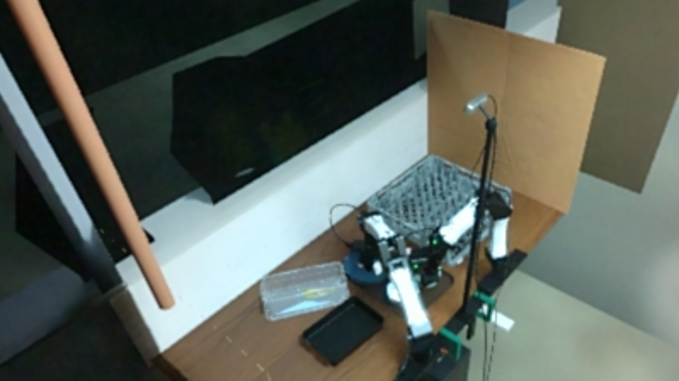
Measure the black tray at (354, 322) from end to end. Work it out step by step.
Real size ≈ 26.6 cm
Edges: (315, 352), (371, 307)
Apparent size = √((371 − 315)² + (352 − 307)²) = 72 px
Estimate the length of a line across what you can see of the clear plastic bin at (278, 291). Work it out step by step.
Real size ≈ 32.9 cm
Edges: (262, 297), (346, 280)
Apparent size = √((346 − 262)² + (297 − 280)²) = 86 px
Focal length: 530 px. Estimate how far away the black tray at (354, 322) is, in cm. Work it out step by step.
Distance from the camera = focal length × real size ÷ apparent size = 530 × 26.6 ÷ 72 = 195.8 cm
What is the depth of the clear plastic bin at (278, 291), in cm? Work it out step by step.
Distance from the camera = focal length × real size ÷ apparent size = 530 × 32.9 ÷ 86 = 202.8 cm
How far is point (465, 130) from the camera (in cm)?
257.4
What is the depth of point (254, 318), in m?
2.051
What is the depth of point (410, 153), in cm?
271.8
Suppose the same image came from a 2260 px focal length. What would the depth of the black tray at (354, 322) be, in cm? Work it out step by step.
Distance from the camera = focal length × real size ÷ apparent size = 2260 × 26.6 ÷ 72 = 834.9 cm
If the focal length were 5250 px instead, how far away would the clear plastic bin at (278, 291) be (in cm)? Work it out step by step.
Distance from the camera = focal length × real size ÷ apparent size = 5250 × 32.9 ÷ 86 = 2008.4 cm
